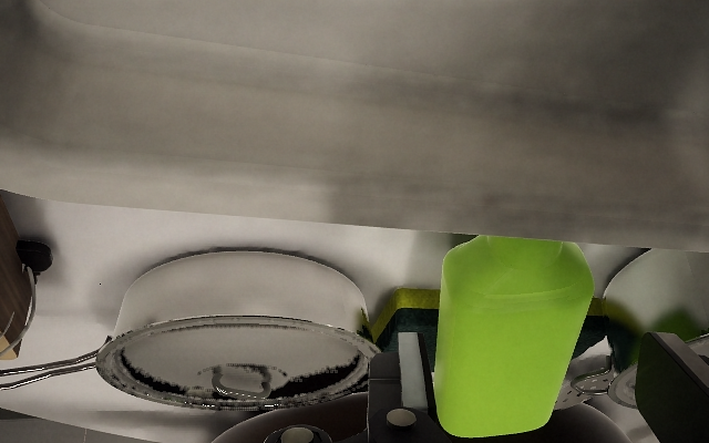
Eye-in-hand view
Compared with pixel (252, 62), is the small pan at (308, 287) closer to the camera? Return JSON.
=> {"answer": false}
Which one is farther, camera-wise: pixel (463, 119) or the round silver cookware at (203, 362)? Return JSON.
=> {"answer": "round silver cookware at (203, 362)"}
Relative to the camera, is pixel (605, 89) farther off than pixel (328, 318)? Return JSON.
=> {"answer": false}
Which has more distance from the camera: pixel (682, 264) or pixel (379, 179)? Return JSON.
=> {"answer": "pixel (682, 264)"}
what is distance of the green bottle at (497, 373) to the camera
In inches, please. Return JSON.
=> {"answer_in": 8.1}
